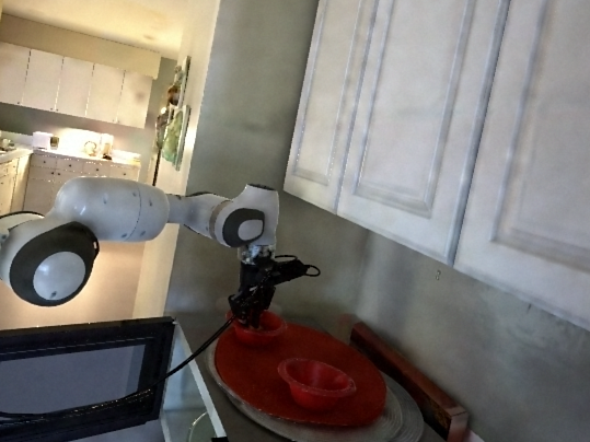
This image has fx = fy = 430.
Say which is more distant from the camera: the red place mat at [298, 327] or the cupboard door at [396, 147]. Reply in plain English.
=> That's the red place mat.
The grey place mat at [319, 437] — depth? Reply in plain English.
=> Roughly 74.4 cm from the viewpoint.
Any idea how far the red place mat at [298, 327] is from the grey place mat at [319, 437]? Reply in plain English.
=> Close to 41.9 cm.
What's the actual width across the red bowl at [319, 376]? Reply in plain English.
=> About 12.7 cm, judging by the image.
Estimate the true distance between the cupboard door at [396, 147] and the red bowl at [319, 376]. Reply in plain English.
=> ~50.1 cm
